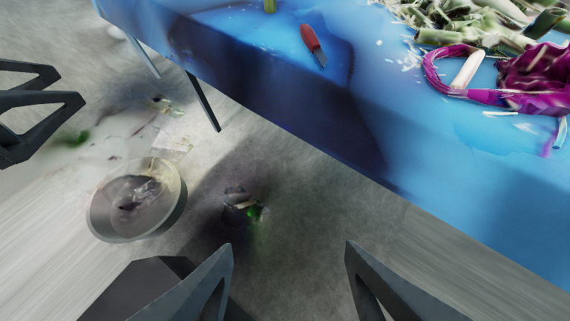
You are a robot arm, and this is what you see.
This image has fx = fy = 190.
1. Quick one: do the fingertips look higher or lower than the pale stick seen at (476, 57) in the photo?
lower
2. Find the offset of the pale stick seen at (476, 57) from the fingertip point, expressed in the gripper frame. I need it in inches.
12.4 inches right, then 5.3 inches up, then 10.4 inches forward
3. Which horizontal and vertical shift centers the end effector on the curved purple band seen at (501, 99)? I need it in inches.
12.2 inches right, then 2.7 inches up
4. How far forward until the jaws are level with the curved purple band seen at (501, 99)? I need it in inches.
7.9 inches
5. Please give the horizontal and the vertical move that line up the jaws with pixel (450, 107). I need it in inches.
9.8 inches right, then 2.3 inches up
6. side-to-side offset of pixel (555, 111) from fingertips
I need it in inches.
14.9 inches right
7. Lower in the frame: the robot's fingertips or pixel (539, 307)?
pixel (539, 307)
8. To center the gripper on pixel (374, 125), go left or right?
right
